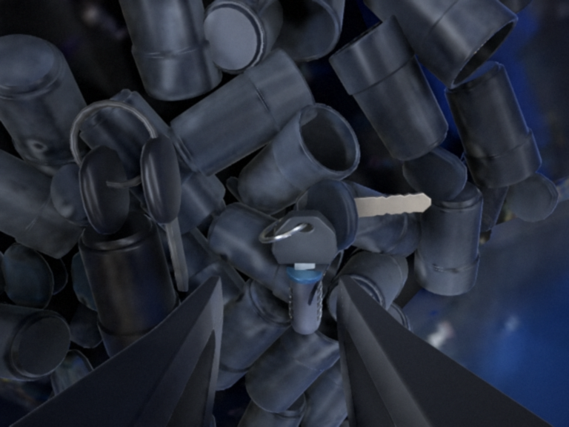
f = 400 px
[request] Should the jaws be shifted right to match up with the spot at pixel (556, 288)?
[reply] yes
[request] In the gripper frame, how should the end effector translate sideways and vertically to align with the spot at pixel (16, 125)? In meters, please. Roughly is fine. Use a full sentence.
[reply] To center the spot at pixel (16, 125) on the tool axis, the gripper moves 0.07 m to the left and 0.04 m up.
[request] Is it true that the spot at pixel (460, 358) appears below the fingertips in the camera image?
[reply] Yes.
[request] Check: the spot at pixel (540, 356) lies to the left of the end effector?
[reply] no
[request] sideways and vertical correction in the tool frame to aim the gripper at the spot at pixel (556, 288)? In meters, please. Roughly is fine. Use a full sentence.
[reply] The sideways and vertical offset from the gripper's axis to the spot at pixel (556, 288) is 0.13 m to the right and 0.05 m down.
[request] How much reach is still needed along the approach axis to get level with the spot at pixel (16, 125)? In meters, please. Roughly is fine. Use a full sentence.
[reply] Measured along the approach axis, the fingertips are short of the spot at pixel (16, 125) by 0.02 m.
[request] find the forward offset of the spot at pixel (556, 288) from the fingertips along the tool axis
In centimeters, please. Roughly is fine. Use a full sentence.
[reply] The axial distance from the jaws to the spot at pixel (556, 288) is 6 cm.
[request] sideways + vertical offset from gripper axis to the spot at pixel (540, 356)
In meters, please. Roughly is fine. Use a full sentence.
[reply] The alignment correction needed for the spot at pixel (540, 356) in the end effector's frame is 0.11 m to the right and 0.07 m down.
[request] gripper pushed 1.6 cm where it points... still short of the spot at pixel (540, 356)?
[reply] yes
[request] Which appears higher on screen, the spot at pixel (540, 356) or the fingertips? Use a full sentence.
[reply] In the picture, the fingertips appear higher than the spot at pixel (540, 356).
